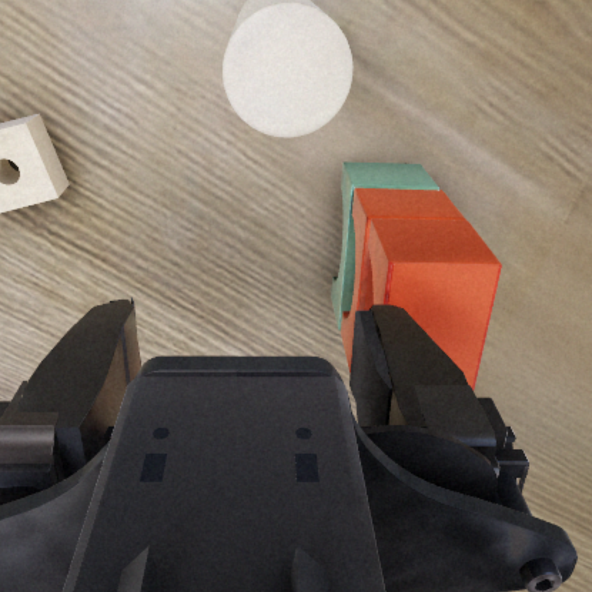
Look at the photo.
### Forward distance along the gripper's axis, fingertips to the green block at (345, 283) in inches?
3

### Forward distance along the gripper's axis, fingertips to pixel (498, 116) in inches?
4

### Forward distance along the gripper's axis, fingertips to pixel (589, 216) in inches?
4

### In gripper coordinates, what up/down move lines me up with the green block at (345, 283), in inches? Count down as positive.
1

